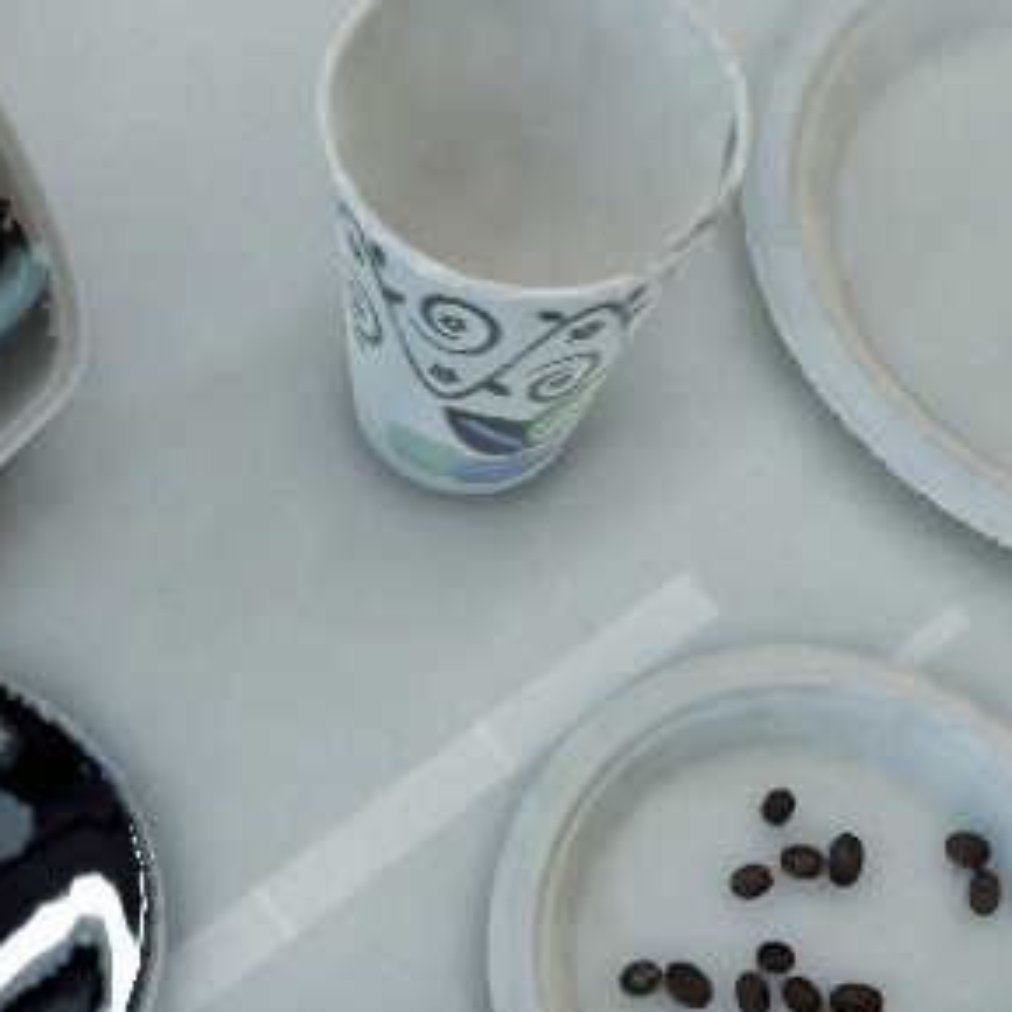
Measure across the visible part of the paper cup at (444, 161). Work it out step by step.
Physical span ~ 8.3 cm
Edges: (318, 72), (650, 308)
Span in the image = sqrt((650 - 318)**2 + (308 - 72)**2) = 407 px
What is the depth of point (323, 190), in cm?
45.2
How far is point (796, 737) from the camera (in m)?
0.39
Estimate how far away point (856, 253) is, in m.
0.45
